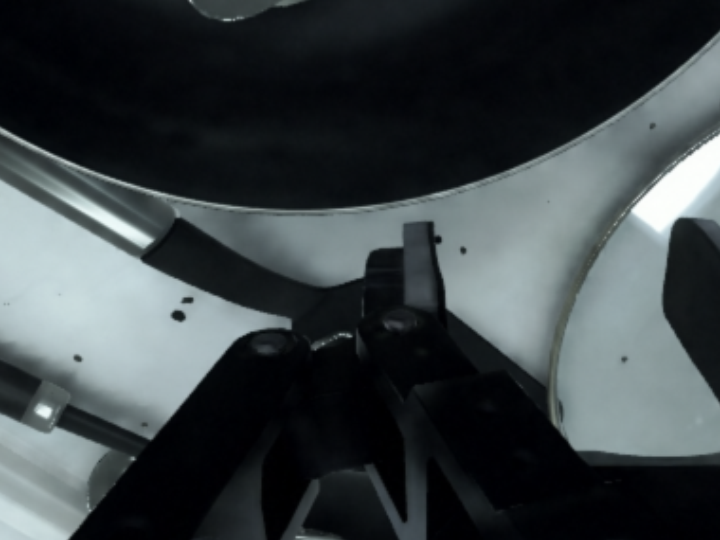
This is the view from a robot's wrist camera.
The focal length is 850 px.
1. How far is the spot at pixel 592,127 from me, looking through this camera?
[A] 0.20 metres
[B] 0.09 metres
[A]
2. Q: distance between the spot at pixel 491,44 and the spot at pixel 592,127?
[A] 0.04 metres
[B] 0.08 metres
[B]
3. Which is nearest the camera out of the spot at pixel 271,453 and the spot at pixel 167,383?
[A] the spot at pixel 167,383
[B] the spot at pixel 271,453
[B]
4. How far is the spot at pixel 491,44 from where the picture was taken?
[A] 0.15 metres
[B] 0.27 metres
[B]
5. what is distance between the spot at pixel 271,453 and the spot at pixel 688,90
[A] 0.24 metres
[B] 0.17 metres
[A]
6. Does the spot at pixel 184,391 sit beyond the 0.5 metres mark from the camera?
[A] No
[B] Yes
[A]
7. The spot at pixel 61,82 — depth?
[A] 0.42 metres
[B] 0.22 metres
[B]
